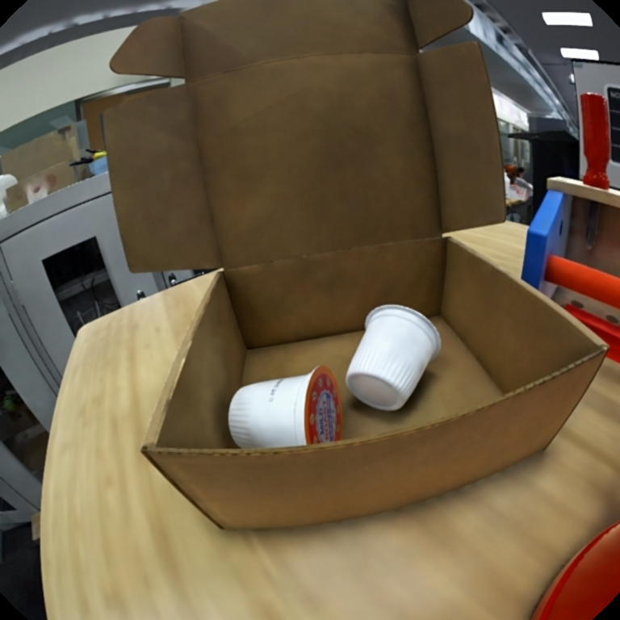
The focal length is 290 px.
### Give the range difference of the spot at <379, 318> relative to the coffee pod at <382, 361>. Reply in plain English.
The additional distance from the camera to the spot at <379, 318>, beyond the coffee pod at <382, 361>, is 2.4 cm.

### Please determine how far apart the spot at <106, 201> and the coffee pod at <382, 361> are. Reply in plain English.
The straight-line distance between the spot at <106, 201> and the coffee pod at <382, 361> is 80.9 cm.

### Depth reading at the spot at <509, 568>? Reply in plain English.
From the lens, the spot at <509, 568> is about 6.3 cm away.

